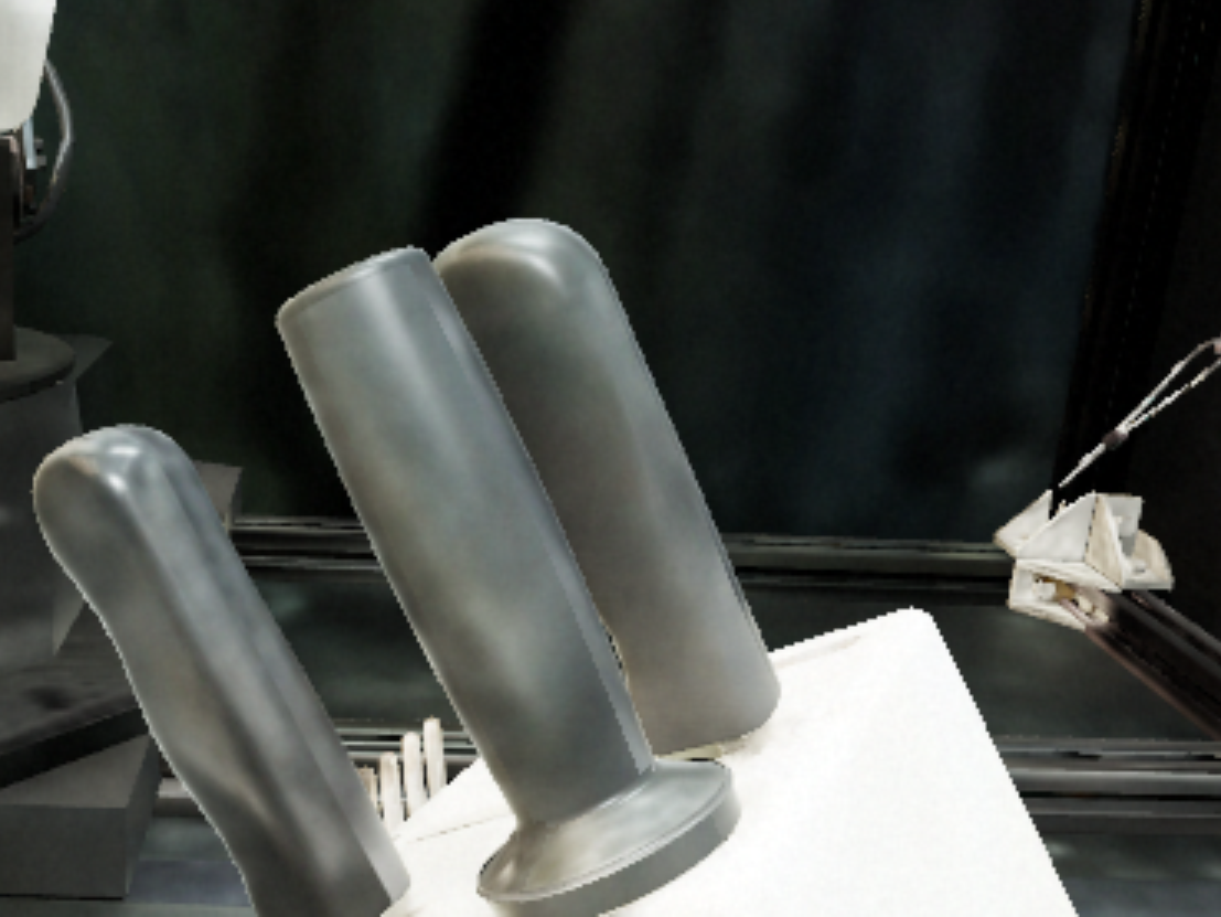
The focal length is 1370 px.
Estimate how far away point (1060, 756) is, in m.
0.389
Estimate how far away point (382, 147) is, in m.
0.507
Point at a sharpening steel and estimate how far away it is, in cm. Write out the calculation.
Pixel: (415, 379)
Edge pixels: (399, 248), (630, 903)
Size in pixels = √((630 - 399)² + (903 - 248)²) = 695 px
Physical size ≈ 5.5 cm
Distance = focal length × physical size / size in pixels = 1370 × 5.5 / 695 = 10.8 cm
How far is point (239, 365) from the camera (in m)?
0.544
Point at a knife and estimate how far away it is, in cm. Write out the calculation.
Pixel: (183, 587)
Edge pixels: (146, 721), (287, 645)
Size in pixels = √((287 - 146)² + (721 - 645)²) = 160 px
Physical size ≈ 1.5 cm
Distance = focal length × physical size / size in pixels = 1370 × 1.5 / 160 = 12.8 cm
